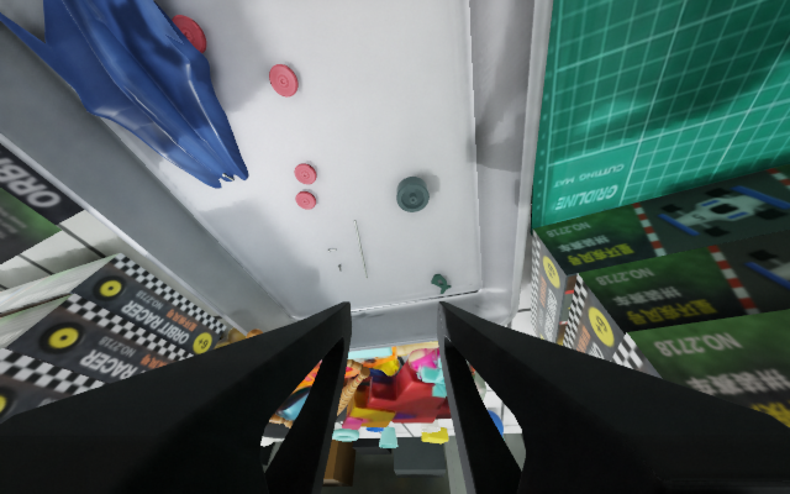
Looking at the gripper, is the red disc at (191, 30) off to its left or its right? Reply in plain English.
Relative to the gripper, the red disc at (191, 30) is on the left.
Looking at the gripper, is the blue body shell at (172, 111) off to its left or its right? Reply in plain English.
Relative to the gripper, the blue body shell at (172, 111) is on the left.
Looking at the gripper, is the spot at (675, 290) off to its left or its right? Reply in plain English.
Relative to the gripper, the spot at (675, 290) is on the right.
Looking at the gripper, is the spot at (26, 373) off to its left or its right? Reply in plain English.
Relative to the gripper, the spot at (26, 373) is on the left.
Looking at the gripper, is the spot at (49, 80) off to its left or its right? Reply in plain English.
Relative to the gripper, the spot at (49, 80) is on the left.
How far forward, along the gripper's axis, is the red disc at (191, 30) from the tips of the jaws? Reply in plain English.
The axial distance from the jaws to the red disc at (191, 30) is 1.9 inches.
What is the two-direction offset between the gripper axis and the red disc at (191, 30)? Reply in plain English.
The in-plane displacement from the gripper axis to the red disc at (191, 30) amounts to 3.6 inches to the left and 4.6 inches up.
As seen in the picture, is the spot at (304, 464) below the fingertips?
Yes.
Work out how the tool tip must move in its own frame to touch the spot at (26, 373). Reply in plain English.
The fingertips will meet the spot at (26, 373) after a gripper-frame move of 8.8 inches to the left, 2.4 inches down and 1.2 inches forward.
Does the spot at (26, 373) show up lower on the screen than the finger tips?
Yes.
